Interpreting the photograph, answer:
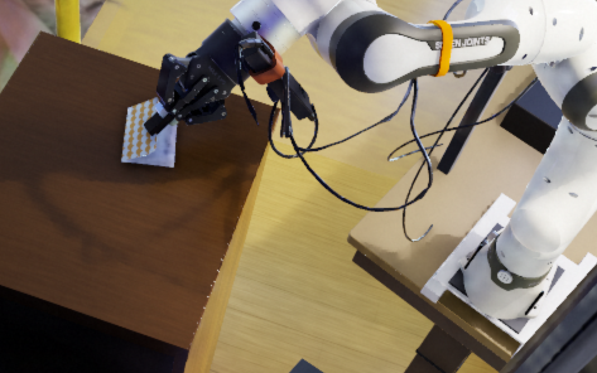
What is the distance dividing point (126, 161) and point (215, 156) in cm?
12.1

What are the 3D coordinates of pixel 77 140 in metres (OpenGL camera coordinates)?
(-0.295, 0.062, -1.199)

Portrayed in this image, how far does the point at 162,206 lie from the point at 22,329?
9.36 inches

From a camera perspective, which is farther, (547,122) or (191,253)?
(547,122)

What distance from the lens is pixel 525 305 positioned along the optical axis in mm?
1850

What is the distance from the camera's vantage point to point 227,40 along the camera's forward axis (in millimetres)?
1143

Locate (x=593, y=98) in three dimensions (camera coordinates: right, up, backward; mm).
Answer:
(410, 122, -1306)

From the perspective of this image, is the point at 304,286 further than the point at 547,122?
Yes

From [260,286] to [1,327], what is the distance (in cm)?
171.8

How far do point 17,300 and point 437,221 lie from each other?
116.5cm

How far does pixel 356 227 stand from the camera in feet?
6.538

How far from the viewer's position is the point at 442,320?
197.4 cm

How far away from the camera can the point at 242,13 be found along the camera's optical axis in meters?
1.140

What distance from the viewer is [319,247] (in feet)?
9.746

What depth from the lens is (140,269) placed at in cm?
110.5

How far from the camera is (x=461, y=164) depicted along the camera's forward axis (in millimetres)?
2156

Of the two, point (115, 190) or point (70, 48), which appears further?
point (70, 48)

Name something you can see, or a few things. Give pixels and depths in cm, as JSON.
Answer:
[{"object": "folded card", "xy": [159, 144], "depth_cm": 120.9}]
